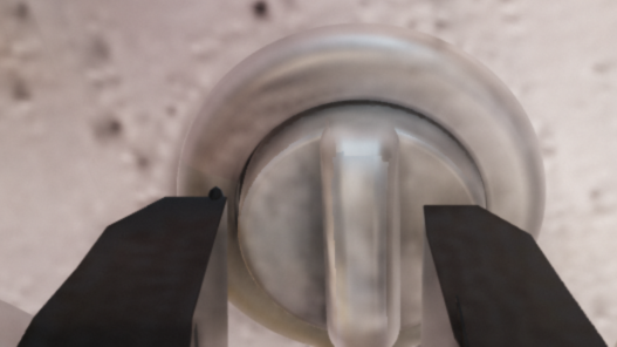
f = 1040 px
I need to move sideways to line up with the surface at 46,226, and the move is 4 cm to the left.
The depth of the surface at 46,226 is 16 cm.
